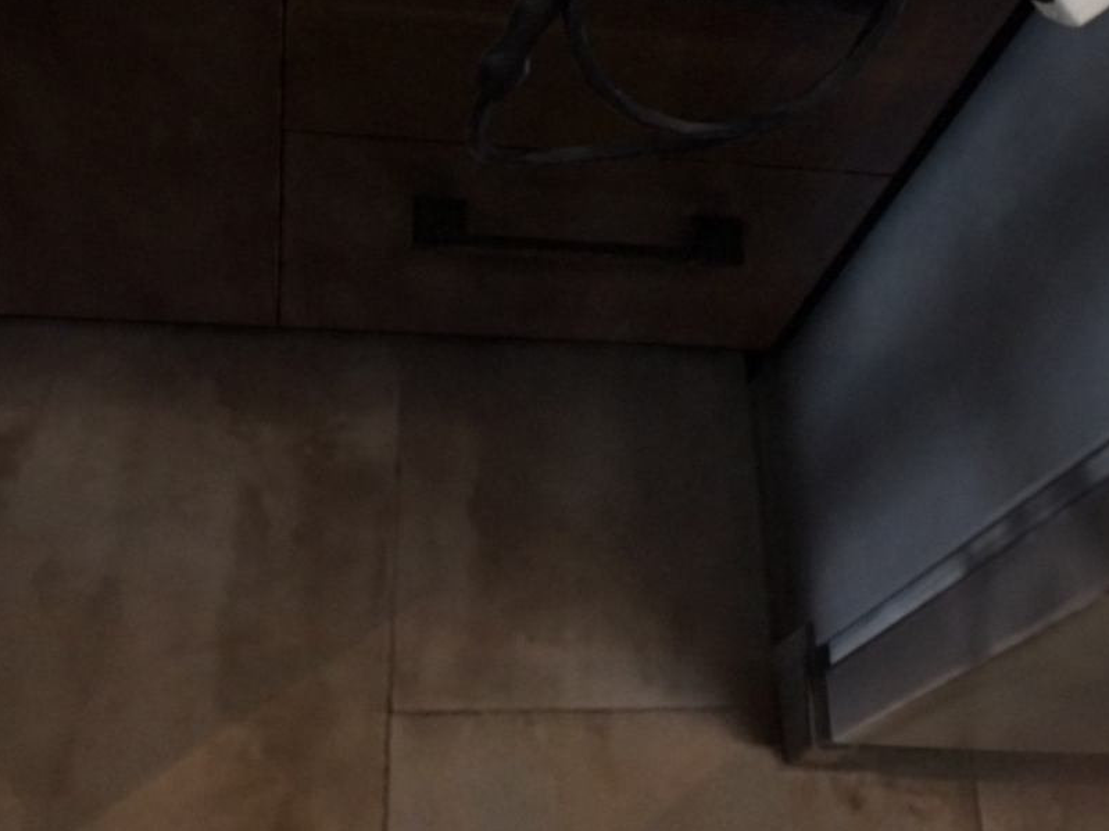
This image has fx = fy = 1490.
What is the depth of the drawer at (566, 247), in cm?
104.7
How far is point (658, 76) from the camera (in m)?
0.86
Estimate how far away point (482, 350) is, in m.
1.26
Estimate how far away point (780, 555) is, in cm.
123.2
